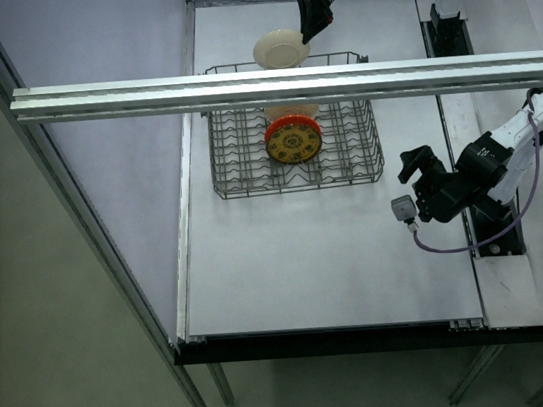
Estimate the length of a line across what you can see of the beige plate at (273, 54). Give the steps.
Actual size ≈ 15.2 cm
Edges: (253, 49), (310, 49)
Size in the image = 310 - 253 = 57 px
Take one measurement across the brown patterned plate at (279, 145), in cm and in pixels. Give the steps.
Actual size ≈ 15.2 cm
Edges: (265, 146), (322, 140)
Size in the image = √((322 - 265)² + (146 - 140)²) = 57 px
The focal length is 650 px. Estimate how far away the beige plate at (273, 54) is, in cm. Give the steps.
Depth = focal length × actual size / size in the image = 650 × 15.2 / 57 = 173.3 cm
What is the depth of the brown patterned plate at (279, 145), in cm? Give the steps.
Depth = focal length × actual size / size in the image = 650 × 15.2 / 57 = 173.3 cm
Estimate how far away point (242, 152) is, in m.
1.82
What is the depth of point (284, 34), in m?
1.67
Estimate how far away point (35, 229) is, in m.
2.62
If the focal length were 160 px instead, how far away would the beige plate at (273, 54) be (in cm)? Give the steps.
Depth = focal length × actual size / size in the image = 160 × 15.2 / 57 = 42.7 cm
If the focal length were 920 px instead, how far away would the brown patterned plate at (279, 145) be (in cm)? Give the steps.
Depth = focal length × actual size / size in the image = 920 × 15.2 / 57 = 245.3 cm
